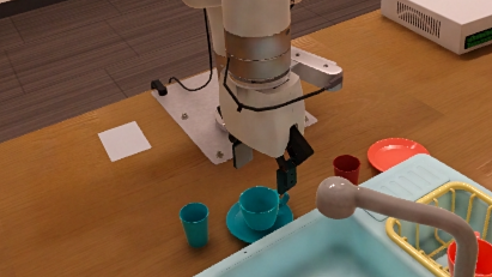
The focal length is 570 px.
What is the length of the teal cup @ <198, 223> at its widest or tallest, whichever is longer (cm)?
Roughly 6cm at its longest.
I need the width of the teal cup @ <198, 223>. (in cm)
Something like 4cm.
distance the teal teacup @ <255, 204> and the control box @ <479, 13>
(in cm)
I'd say 68cm.
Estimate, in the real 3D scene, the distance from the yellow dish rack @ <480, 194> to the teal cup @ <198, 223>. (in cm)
Estimated: 37cm.
